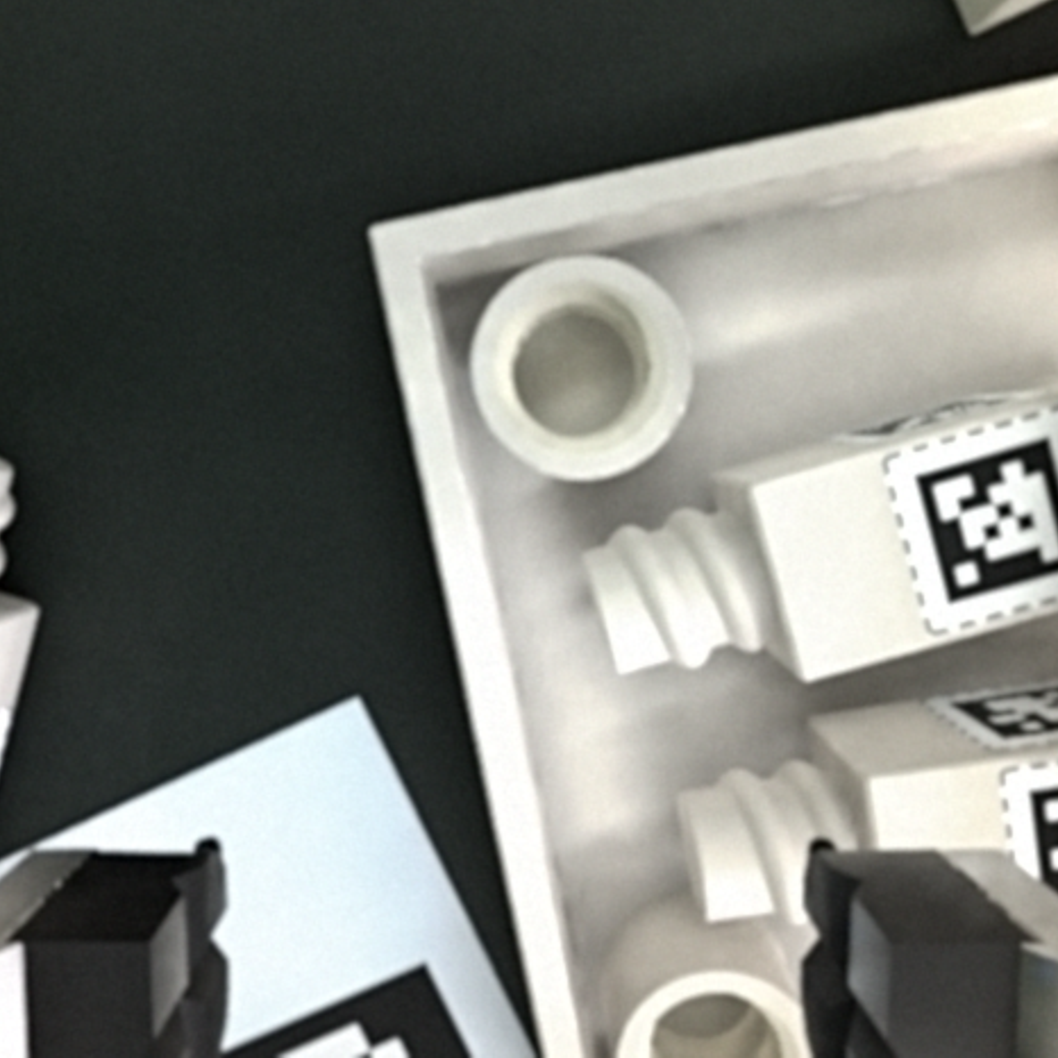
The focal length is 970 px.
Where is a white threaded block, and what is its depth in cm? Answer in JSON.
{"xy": [907, 546], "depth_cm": 13.7}
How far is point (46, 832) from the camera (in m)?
0.184
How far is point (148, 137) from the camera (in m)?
0.172
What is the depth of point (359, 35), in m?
0.169
